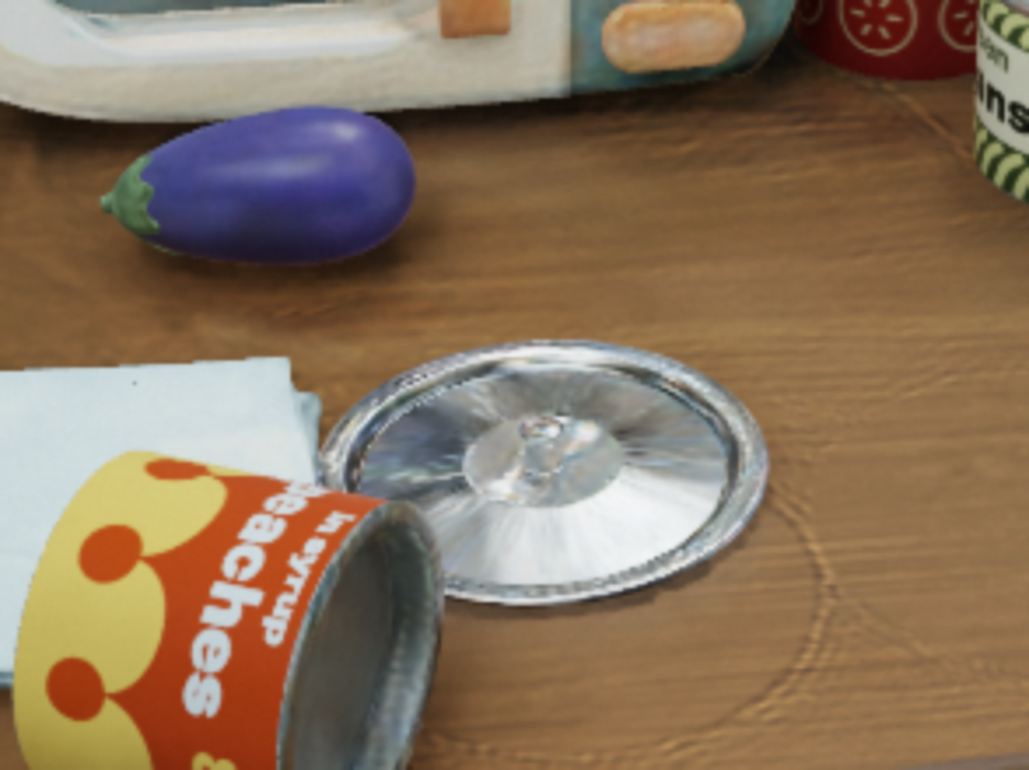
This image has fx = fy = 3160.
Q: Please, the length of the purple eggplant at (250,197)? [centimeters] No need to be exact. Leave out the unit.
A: 7
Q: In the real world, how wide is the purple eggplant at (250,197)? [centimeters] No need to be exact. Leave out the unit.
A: 4
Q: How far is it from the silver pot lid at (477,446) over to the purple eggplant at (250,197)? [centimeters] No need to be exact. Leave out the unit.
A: 9
